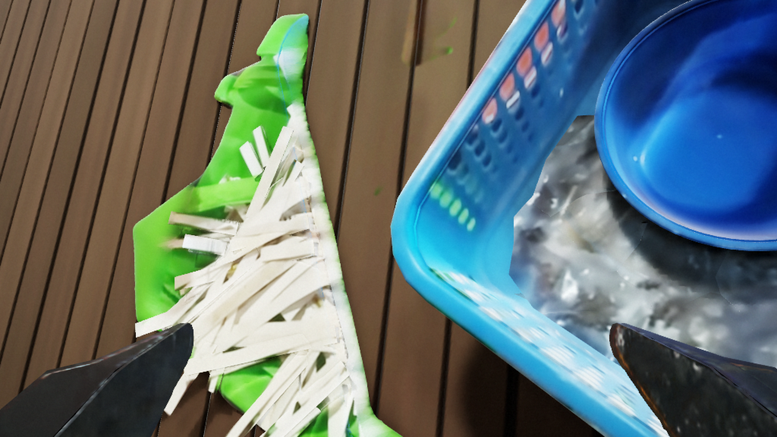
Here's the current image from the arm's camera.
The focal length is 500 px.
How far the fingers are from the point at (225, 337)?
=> Approximately 36.5 centimeters.
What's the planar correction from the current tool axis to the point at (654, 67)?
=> Right by 19.7 centimeters, then up by 7.9 centimeters.
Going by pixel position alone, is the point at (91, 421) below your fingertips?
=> Yes.
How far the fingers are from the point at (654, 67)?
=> Approximately 32.1 centimeters.
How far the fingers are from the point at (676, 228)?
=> Approximately 24.1 centimeters.
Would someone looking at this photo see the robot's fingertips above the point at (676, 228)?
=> No.
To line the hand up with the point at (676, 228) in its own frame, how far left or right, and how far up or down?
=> Right by 17.7 centimeters, then down by 1.9 centimeters.
